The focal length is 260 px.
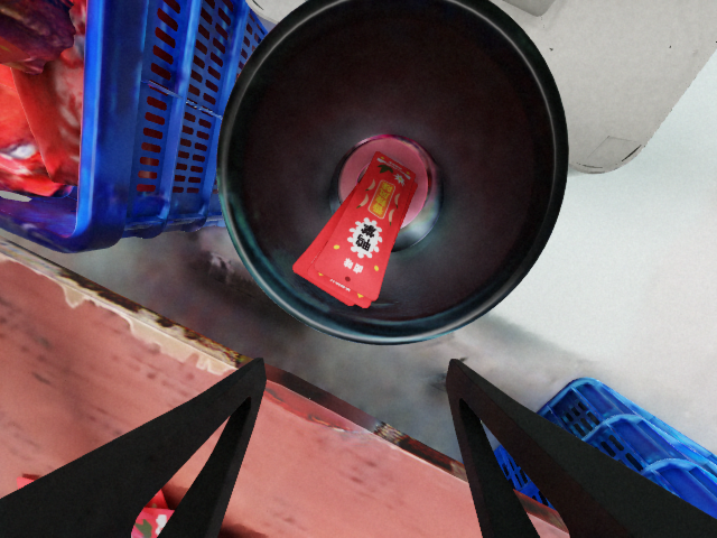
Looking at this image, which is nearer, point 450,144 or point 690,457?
point 450,144

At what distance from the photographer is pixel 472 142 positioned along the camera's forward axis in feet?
0.879

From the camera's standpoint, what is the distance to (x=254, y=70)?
0.176m

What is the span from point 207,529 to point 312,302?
164 mm

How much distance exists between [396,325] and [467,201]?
19.3cm

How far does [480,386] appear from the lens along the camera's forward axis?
0.081 metres

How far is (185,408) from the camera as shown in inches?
2.72

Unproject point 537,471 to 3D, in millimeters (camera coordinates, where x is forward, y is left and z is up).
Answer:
(56, -39, -44)

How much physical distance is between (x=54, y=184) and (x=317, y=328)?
427mm

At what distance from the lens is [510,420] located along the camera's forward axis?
6.5cm

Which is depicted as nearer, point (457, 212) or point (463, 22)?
point (463, 22)

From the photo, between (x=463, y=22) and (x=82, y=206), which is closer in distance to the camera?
(x=463, y=22)

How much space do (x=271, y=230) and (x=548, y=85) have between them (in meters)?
0.233

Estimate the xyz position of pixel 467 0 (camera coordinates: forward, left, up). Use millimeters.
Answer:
(152, -65, 160)

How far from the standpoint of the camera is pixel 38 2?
23.4 cm

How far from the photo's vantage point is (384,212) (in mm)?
303

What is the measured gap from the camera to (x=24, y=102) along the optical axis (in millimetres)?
290
